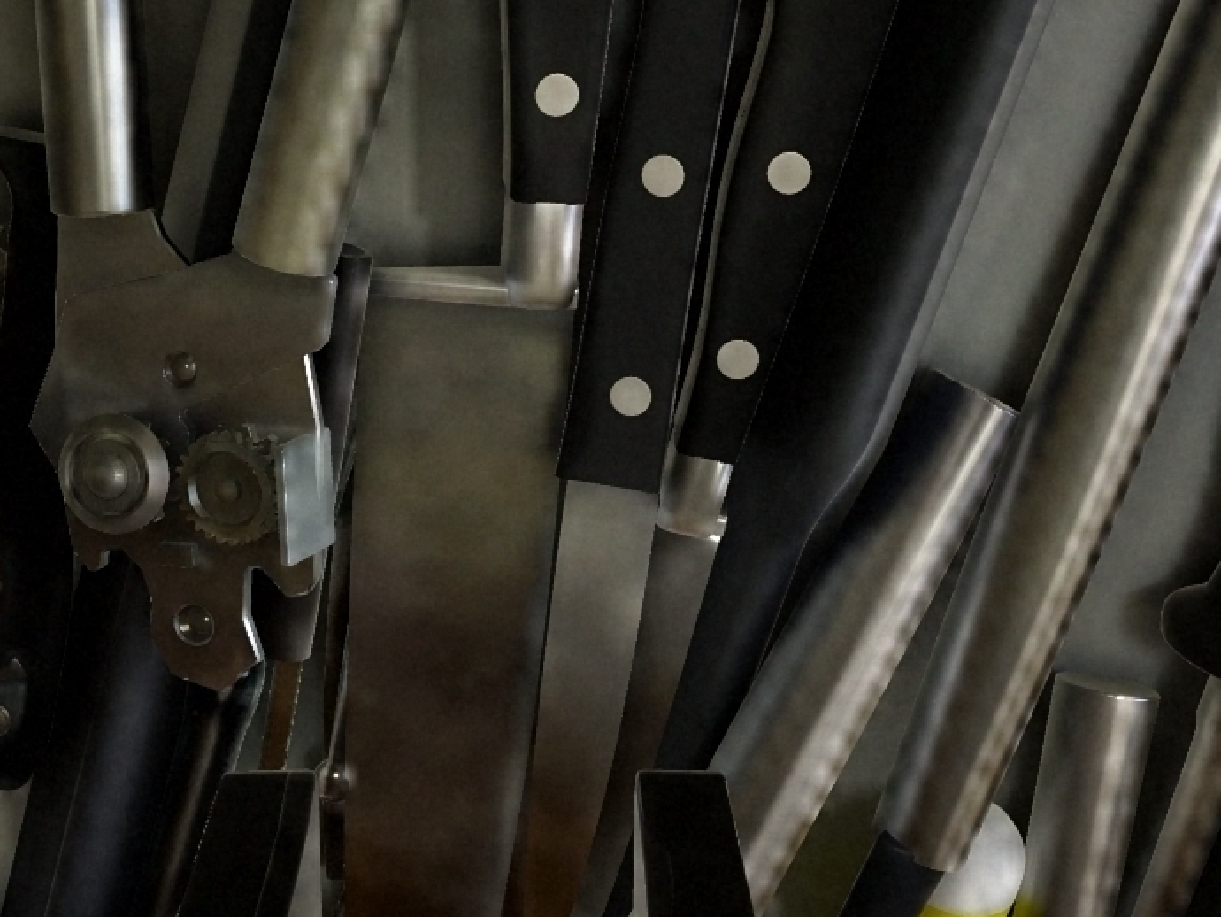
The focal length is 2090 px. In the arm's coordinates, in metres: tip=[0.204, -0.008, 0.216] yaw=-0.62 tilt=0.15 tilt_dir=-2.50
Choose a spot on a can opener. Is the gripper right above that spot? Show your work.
Can opener: at (202, 376)
Where the gripper would land: (549, 172)
Offset right in the picture ≈ -0.056 m
Offset up in the picture ≈ -0.029 m
Picture right, in the arm's axes = (cos(yaw), sin(yaw)) = (cos(-0.62), sin(-0.62)) = (0.814, -0.581)
Picture up, in the arm's axes = (-sin(yaw), cos(yaw)) = (0.581, 0.814)
Move = offset right × picture right + offset up × picture up = -0.056 × (0.814, -0.581) + (-0.029) × (0.581, 0.814) = (-0.062, 0.009) m
New position = tip + move = (0.204, -0.008) + (-0.062, 0.009) = (0.142, 0.001) m
Distance to move = √((-0.062)² + 0.009²) = 0.063 m
Lined up (within 0.02 m)? 0.063 ≥ 0.02, so no
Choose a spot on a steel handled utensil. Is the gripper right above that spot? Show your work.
Steel handled utensil: at (988, 670)
Where the gripper would land: (549, 172)
Offset right in the picture ≈ 0.076 m
Offset up in the picture ≈ -0.084 m
Picture right, in the arm's axes = (cos(yaw), sin(yaw)) = (cos(-0.62), sin(-0.62)) = (0.814, -0.581)
Picture up, in the arm's axes = (-sin(yaw), cos(yaw)) = (0.581, 0.814)
Move = offset right × picture right + offset up × picture up = 0.076 × (0.814, -0.581) + (-0.084) × (0.581, 0.814) = (0.013, -0.113) m
New position = tip + move = (0.204, -0.008) + (0.013, -0.113) = (0.217, -0.121) m
Distance to move = √(0.013² + (-0.113)²) = 0.114 m
Lined up (within 0.02 m)? 0.114 ≥ 0.02, so no
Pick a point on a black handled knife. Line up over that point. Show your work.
Black handled knife: at (614, 392)
Where the gripper would land: (549, 172)
Offset right in the picture ≈ 0.011 m
Offset up in the picture ≈ -0.038 m
Picture right, in the arm's axes = (cos(yaw), sin(yaw)) = (cos(-0.62), sin(-0.62)) = (0.814, -0.581)
Picture up, in the arm's axes = (-sin(yaw), cos(yaw)) = (0.581, 0.814)
Move = offset right × picture right + offset up × picture up = 0.011 × (0.814, -0.581) + (-0.038) × (0.581, 0.814) = (-0.013, -0.037) m
New position = tip + move = (0.204, -0.008) + (-0.013, -0.037) = (0.191, -0.045) m
Distance to move = √((-0.013)² + (-0.037)²) = 0.039 m
Lined up already (within 0.02 m)? 0.039 ≥ 0.02, so no
